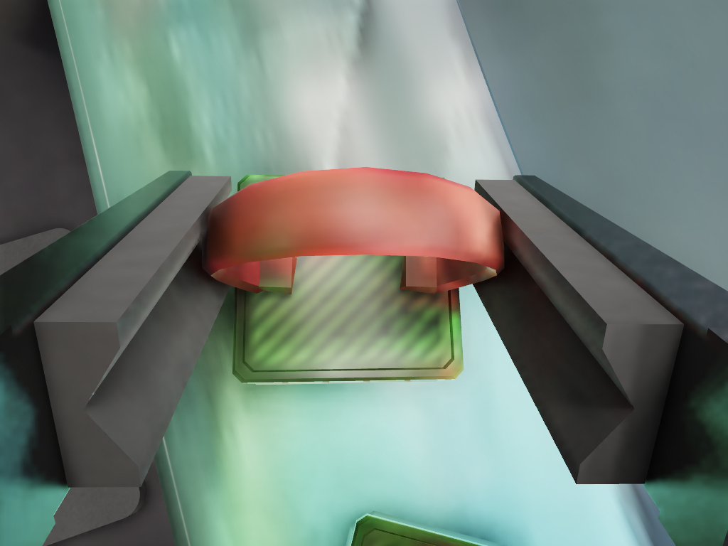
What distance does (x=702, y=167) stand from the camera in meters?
0.157

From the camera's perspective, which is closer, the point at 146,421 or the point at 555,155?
the point at 146,421

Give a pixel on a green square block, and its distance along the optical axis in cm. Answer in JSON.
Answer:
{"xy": [371, 291], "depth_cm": 11.7}

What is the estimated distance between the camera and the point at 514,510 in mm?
133

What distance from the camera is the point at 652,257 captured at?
0.236 ft

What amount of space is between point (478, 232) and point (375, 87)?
83mm

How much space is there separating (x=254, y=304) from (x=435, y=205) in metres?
0.048

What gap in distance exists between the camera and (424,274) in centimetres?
11.6

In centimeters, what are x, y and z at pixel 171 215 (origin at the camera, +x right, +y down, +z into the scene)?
(-2.8, -0.8, 8.7)

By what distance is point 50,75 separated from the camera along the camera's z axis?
3.151 feet

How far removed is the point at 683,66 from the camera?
16.3cm

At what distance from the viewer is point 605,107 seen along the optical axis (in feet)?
0.523

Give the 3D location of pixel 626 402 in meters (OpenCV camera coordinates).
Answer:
(0.027, 0.013, 0.062)

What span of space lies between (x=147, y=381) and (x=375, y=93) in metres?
0.107

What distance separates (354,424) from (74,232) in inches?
3.14

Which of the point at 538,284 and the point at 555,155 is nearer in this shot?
the point at 538,284

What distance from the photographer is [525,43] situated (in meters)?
0.163

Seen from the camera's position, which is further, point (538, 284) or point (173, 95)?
point (173, 95)
